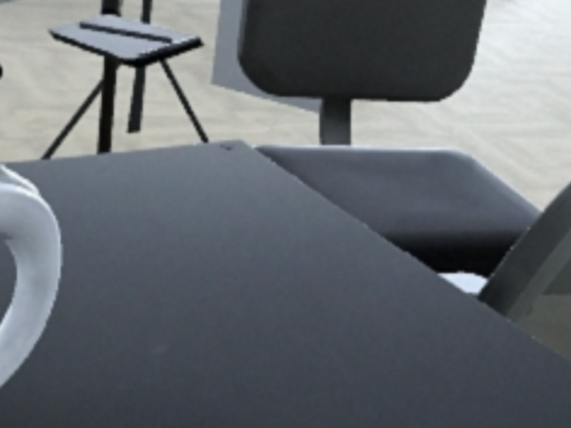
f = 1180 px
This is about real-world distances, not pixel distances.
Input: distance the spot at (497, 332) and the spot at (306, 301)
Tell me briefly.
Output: They're about 5.9 inches apart.
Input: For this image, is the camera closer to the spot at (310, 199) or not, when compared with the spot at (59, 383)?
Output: No.
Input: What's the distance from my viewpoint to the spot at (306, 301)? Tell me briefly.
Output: I'd estimate 35.6 inches.
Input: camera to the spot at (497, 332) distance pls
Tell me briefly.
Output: The spot at (497, 332) sits about 35.3 inches away.
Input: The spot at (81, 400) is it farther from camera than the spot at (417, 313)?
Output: No.
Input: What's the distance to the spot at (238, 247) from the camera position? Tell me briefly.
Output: Approximately 38.6 inches.
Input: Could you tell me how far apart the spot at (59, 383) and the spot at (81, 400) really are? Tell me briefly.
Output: Just about 0.9 inches.
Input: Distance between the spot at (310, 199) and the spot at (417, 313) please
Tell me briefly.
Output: roughly 8.8 inches
